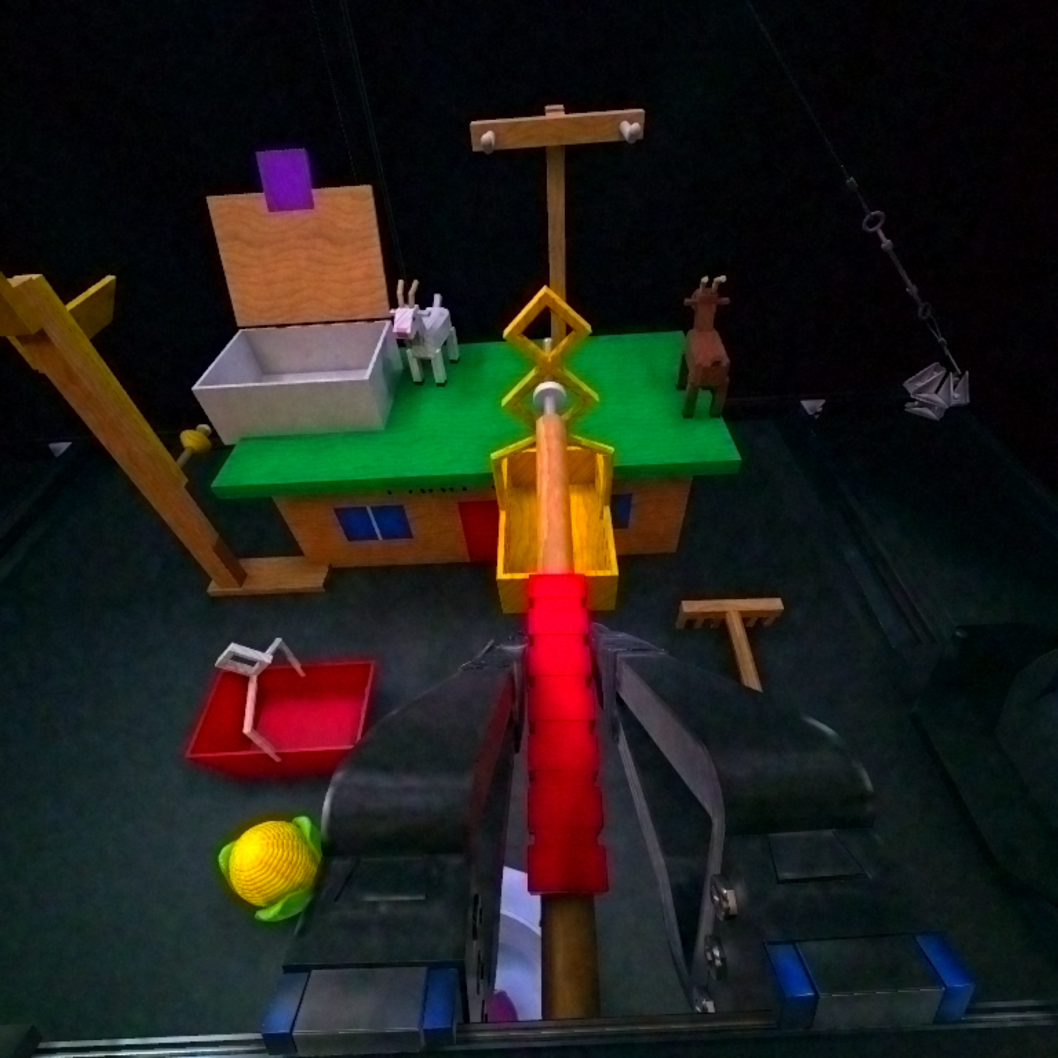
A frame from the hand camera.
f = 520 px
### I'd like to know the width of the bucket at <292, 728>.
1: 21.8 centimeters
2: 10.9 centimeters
2: 10.9 centimeters

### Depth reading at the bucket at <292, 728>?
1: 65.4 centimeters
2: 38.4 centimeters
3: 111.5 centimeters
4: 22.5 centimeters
2: 38.4 centimeters

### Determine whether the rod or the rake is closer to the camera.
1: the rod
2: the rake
1: the rod

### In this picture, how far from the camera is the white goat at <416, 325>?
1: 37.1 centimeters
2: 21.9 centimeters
1: 37.1 centimeters

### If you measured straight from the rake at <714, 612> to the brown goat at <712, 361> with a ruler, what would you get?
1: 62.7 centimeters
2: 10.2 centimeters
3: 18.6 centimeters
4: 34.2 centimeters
3: 18.6 centimeters

